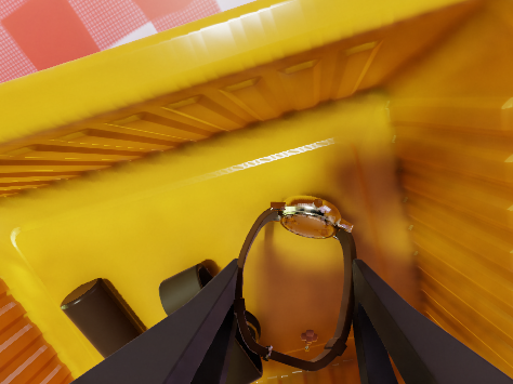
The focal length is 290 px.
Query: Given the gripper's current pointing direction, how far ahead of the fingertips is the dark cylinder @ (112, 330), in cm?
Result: 0.9 cm
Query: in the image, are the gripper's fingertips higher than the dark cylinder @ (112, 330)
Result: yes
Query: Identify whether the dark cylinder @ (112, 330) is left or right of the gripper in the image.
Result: left
